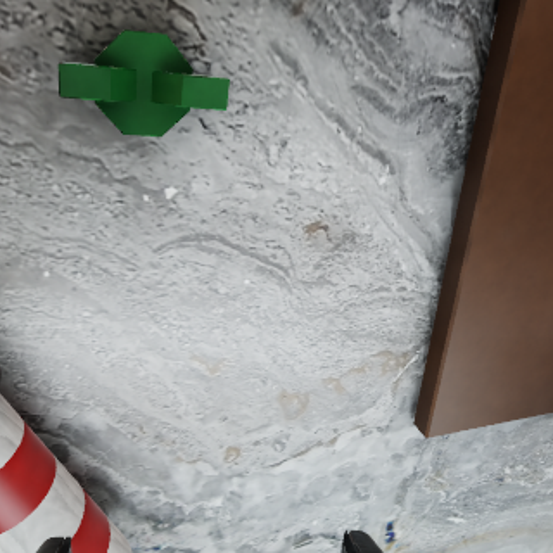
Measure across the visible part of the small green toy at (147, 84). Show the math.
Real size ~ 3.8 cm
Opposite edges: (58, 75), (227, 92)
Size in the image = sqrt((227 - 58)**2 + (92 - 75)**2) = 170 px
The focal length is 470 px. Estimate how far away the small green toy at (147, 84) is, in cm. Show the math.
Depth = focal length * real size / size in the image = 470 * 3.8 / 170 = 10.5 cm
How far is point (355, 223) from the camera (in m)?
0.163
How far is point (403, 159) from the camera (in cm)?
15.6
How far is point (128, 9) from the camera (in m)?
0.122
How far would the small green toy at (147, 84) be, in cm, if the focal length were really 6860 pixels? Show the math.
Depth = focal length * real size / size in the image = 6860 * 3.8 / 170 = 153.3 cm
